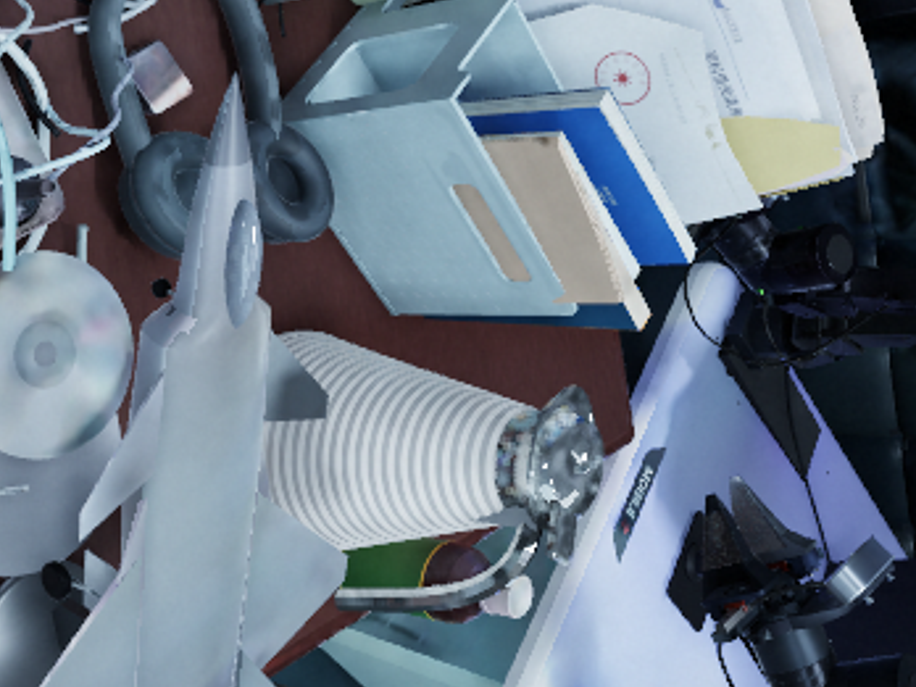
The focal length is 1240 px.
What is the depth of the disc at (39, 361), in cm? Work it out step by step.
True size ≈ 11.7 cm
Endpoints: (39, 250), (39, 457)
Size in pixels = 457 − 250 = 207 px
Depth = focal length × true size / size in pixels = 1240 × 11.7 / 207 = 70.1 cm
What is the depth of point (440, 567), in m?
0.887
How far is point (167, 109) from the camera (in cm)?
87.0
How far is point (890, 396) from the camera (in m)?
2.059
